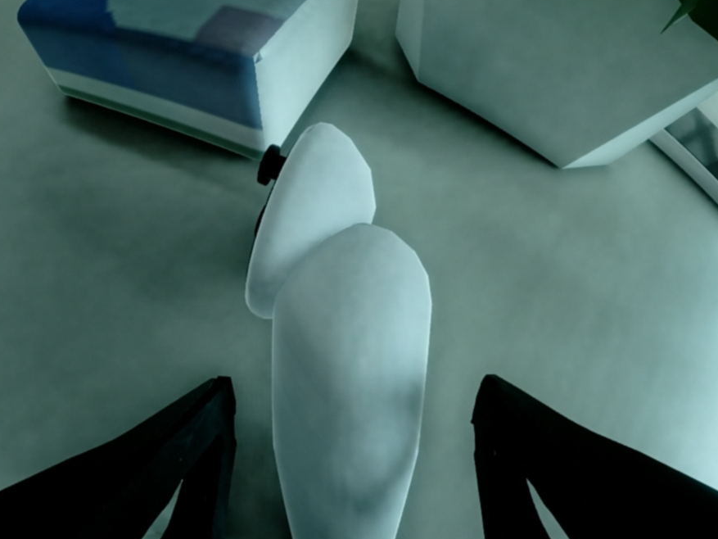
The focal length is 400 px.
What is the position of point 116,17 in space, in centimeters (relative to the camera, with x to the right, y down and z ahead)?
(-7.7, -8.2, 9.6)

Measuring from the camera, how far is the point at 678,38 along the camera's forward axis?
0.283ft

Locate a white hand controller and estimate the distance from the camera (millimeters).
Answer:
(332, 306), 83 millimeters

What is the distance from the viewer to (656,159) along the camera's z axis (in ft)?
0.613

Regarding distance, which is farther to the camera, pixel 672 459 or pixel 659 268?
pixel 659 268

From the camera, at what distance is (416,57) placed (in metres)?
0.165

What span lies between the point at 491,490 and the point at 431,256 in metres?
0.089

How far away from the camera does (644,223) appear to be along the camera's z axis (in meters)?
0.170

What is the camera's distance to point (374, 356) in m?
0.083

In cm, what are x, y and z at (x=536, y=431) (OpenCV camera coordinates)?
(3.0, 2.7, 5.9)

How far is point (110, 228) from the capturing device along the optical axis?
136 millimetres

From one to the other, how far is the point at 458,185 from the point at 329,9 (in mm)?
85

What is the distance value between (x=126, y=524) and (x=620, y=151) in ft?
0.693

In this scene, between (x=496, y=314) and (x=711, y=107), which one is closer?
(x=496, y=314)

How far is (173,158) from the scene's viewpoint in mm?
148

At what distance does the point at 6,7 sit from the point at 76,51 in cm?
20.1

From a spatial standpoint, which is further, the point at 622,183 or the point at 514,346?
the point at 622,183

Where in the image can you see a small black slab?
(693, 142)

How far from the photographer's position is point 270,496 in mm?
115
